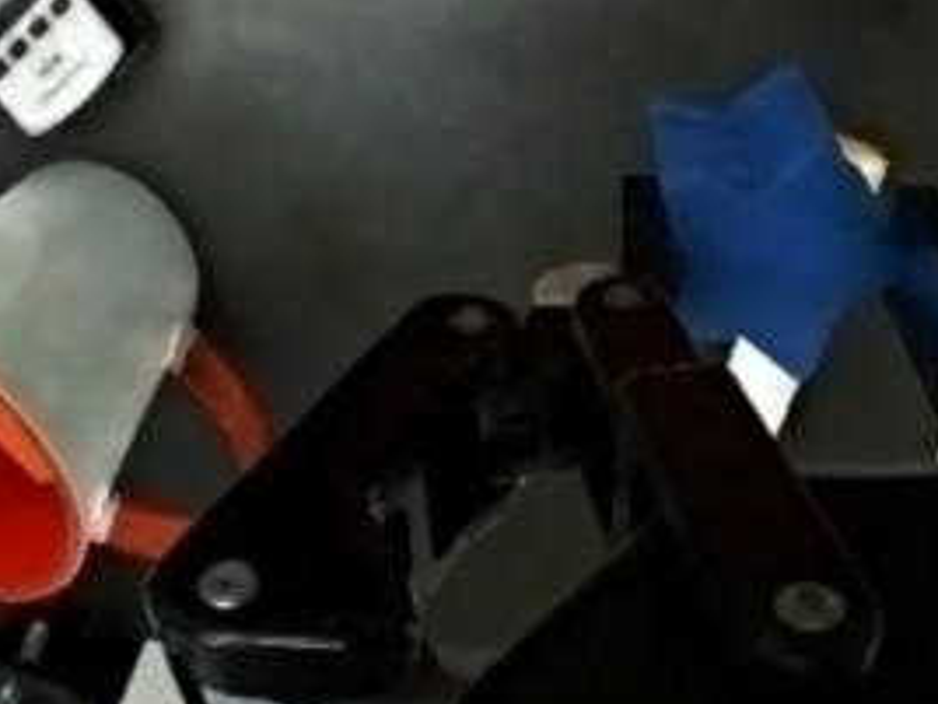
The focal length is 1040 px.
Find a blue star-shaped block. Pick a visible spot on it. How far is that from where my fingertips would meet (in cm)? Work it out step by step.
Where the fingertips would meet: at (776, 227), depth ≈ 17.3 cm
Blue star-shaped block: at (775, 236), depth ≈ 15.9 cm
Ahead = object depth − fingertip depth = 15.9 − 17.3 = -1.4 cm
Right of the fingertips ≈ -0.3 cm
Down from the fingertips ≈ 0.1 cm
Distance = √(ahead² + right² + down²) = √((-1.4)² + (-0.3)² + 0.1²) = 1.4 cm
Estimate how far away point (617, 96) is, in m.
0.284
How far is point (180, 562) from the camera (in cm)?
8.4
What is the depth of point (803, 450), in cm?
33.9
